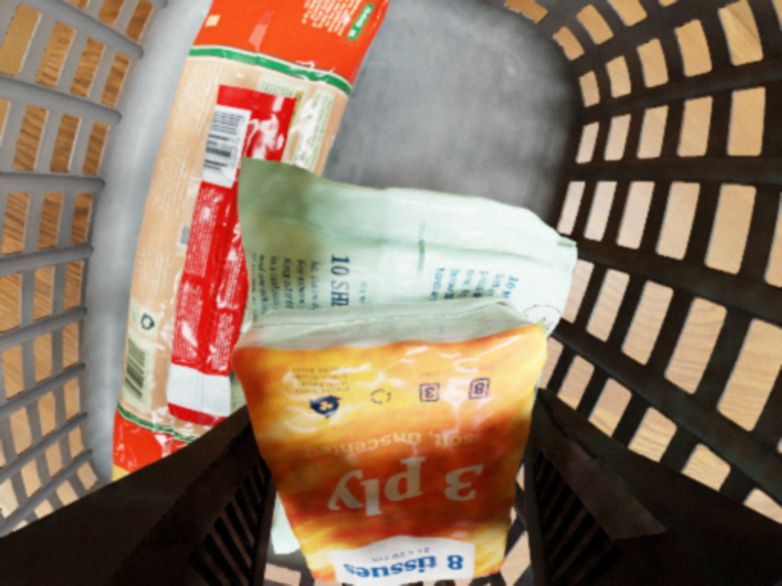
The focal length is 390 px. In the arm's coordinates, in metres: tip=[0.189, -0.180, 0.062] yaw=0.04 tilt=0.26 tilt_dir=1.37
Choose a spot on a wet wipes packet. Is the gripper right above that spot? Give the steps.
Wet wipes packet: pixel (304, 212)
Where the gripper would land: (397, 388)
Offset right in the image ≈ -0.021 m
Offset up in the image ≈ 0.050 m
Image right, in the arm's axes = (cos(yaw), sin(yaw)) = (cos(0.04), sin(0.04)) = (0.999, 0.040)
Image up, in the arm's axes = (-sin(yaw), cos(yaw)) = (-0.040, 0.999)
Move = offset right · image right + offset up · image up = -0.021 · (0.999, 0.040) + 0.050 · (-0.040, 0.999) = (-0.023, 0.049) m
Goal = tip + move = (0.189, -0.180) + (-0.023, 0.049) = (0.166, -0.131) m
Distance to move = √((-0.023)² + 0.049²) = 0.054 m
Lined up (within 0.02 m)? 0.054 ≥ 0.02, so no
